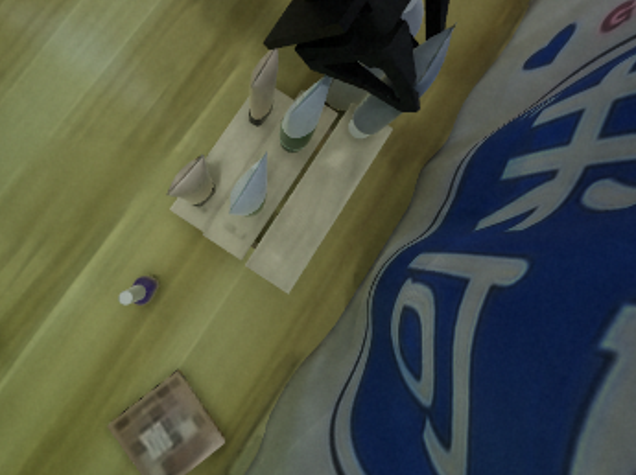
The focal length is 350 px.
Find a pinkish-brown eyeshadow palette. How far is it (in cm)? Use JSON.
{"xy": [170, 417], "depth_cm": 41.3}
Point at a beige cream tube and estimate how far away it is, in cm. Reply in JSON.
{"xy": [201, 183], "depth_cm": 31.7}
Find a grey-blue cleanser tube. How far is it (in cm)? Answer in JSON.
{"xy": [430, 50], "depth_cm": 21.2}
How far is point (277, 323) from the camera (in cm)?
44.0
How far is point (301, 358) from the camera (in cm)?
43.8
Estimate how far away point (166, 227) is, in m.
0.44
